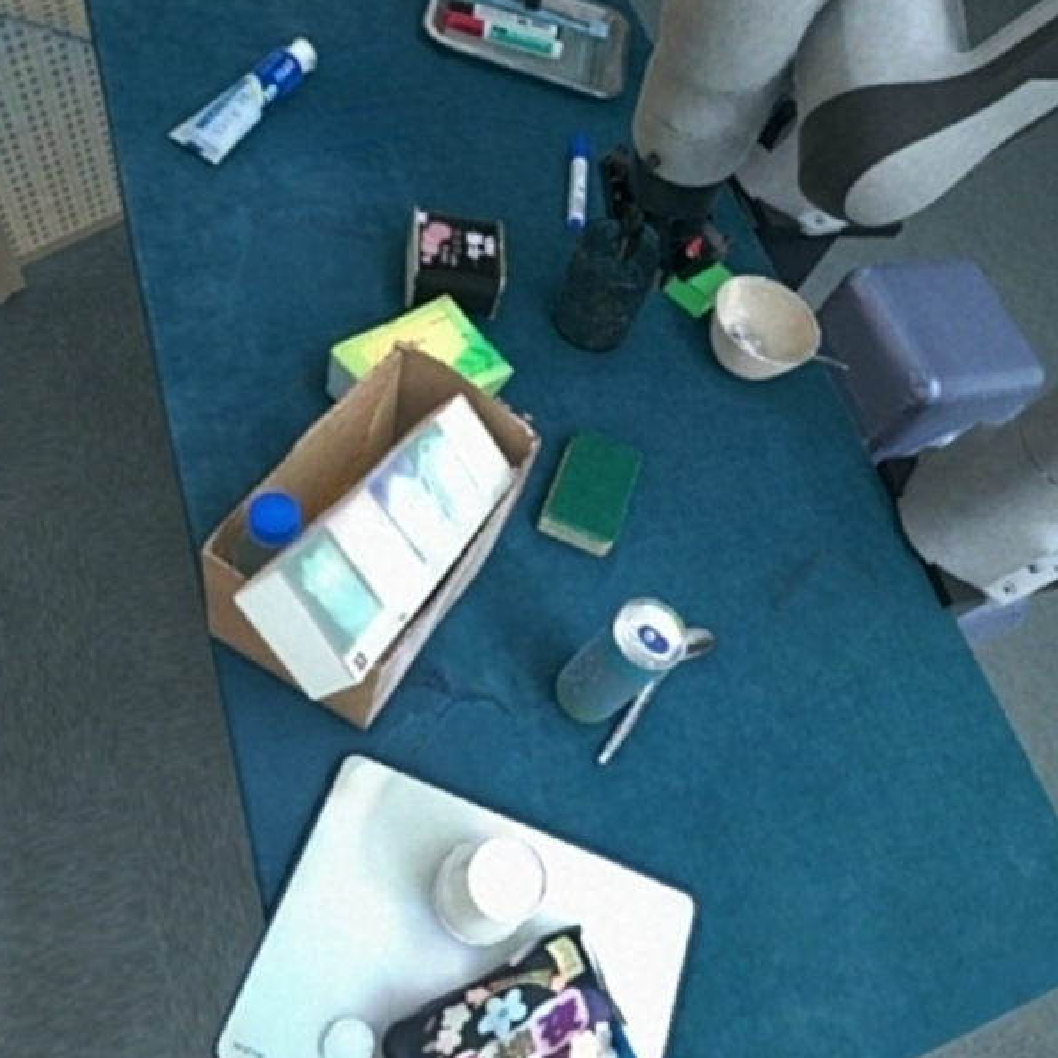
How far should the jaws open to grab the white long carton? Answer in a sentence. The real-world width of the white long carton is close to 78 mm.
From where this photo was taken, how far away is the dark package? Answer in a sentence. The scene depth at the dark package is 530 mm.
dist the black pen holder at pixel (573, 308) to the dark package at pixel (523, 1042)? Answer in a sentence. The dark package at pixel (523, 1042) lies at a distance from the black pen holder at pixel (573, 308) of about 648 mm.
The white long carton or the metal tray, which one's closer? Answer in a sentence. Depth-wise, of the metal tray and the white long carton, the nearer is the white long carton.
Range to the white bowl? Answer in a sentence. Measured from the camera, the white bowl is 886 mm away.
